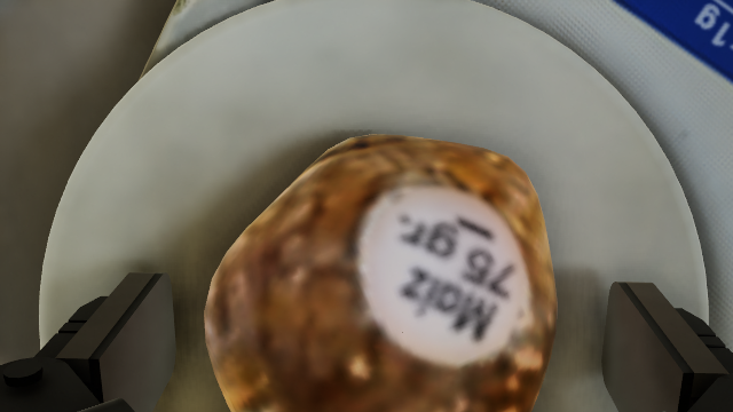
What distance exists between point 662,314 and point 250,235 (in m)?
0.072

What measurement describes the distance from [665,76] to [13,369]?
0.461ft

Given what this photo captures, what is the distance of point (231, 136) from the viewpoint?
0.155 metres

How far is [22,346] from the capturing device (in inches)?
8.61

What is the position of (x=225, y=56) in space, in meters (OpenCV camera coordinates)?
(-0.029, -0.030, 0.154)

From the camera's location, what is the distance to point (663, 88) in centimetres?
16.7

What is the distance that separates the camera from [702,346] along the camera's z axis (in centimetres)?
11.7

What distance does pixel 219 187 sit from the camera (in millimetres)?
155

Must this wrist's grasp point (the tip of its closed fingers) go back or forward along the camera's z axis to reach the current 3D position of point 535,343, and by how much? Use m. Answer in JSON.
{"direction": "back", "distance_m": 0.031}

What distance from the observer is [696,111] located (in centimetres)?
16.7

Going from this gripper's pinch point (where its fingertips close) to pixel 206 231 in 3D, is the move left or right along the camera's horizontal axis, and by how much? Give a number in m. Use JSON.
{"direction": "left", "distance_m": 0.038}

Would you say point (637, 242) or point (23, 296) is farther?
point (23, 296)

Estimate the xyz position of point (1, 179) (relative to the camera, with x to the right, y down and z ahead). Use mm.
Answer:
(-103, -8, 213)

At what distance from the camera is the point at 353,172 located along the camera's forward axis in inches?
5.01

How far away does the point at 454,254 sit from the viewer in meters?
0.118

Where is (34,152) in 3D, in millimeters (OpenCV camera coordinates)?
(-93, -15, 211)

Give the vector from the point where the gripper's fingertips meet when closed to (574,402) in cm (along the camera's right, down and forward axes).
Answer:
(3.9, 2.0, 0.2)

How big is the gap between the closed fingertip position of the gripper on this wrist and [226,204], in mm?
40

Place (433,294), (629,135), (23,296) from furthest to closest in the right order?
(23,296) → (629,135) → (433,294)

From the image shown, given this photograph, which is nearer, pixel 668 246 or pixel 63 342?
pixel 63 342

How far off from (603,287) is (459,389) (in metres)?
0.052

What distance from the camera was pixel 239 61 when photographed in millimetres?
154

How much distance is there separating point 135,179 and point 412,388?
0.076m

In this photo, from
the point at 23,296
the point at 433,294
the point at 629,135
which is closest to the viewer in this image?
the point at 433,294

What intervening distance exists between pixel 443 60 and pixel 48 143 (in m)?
0.120

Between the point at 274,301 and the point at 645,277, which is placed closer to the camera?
the point at 274,301

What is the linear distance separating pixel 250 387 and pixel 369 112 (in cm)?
6.2
